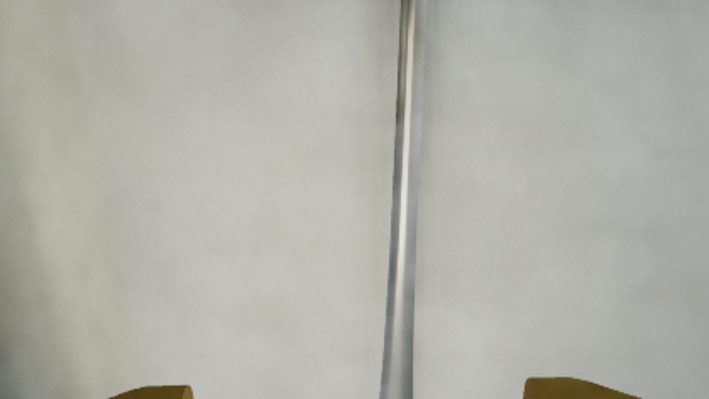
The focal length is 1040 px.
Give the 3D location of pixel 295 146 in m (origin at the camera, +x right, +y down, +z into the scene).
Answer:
(-0.008, -0.008, 0.150)

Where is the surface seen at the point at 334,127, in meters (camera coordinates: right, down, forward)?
(-0.003, -0.010, 0.148)

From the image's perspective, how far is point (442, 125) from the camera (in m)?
0.147

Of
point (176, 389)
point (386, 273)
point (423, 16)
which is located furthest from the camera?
point (386, 273)

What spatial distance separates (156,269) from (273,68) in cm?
3.8

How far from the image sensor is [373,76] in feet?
0.474

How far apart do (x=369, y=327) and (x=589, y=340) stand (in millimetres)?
35

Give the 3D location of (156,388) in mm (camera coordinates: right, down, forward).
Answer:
(-17, 16, 91)

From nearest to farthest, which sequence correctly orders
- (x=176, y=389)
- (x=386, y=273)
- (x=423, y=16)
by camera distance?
(x=176, y=389) → (x=423, y=16) → (x=386, y=273)

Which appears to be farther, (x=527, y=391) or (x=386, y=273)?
(x=386, y=273)

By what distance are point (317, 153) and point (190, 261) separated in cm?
2.7

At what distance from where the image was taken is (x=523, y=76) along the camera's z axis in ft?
0.471

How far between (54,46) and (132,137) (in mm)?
16

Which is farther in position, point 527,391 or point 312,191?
point 312,191

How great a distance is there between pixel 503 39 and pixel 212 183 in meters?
0.047

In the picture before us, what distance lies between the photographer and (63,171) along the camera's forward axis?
6.00 inches

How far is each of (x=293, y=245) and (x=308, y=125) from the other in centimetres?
2.0

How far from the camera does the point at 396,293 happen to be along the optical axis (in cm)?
15.6

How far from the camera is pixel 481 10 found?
0.140 meters

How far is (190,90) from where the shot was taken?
0.480 ft

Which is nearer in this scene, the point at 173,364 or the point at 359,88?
the point at 359,88

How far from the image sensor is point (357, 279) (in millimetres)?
159

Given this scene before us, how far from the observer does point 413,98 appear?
0.460 ft
